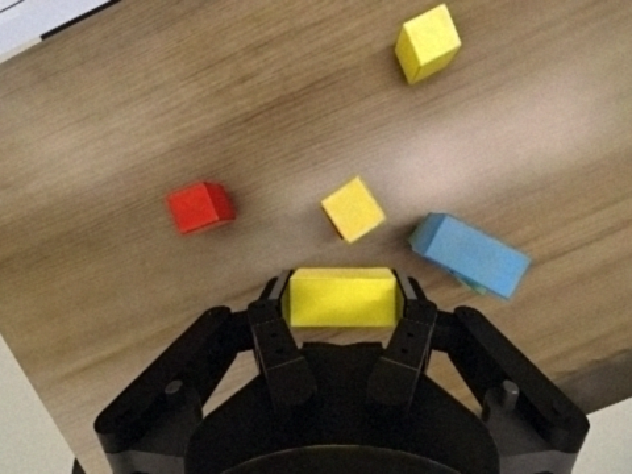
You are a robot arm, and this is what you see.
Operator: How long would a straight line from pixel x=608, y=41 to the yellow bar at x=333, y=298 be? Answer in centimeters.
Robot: Just about 27.8 cm.
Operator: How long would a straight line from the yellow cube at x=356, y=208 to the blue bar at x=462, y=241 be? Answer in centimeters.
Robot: Just about 6.6 cm.
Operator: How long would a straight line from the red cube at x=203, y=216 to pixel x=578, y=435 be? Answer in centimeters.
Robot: Just about 20.8 cm.
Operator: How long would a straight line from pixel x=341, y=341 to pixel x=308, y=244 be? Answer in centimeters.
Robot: Just about 8.8 cm.
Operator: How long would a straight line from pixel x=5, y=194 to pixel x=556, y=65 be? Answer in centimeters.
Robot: Just about 44.2 cm.
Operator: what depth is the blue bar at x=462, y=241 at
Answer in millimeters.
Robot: Around 151 mm.
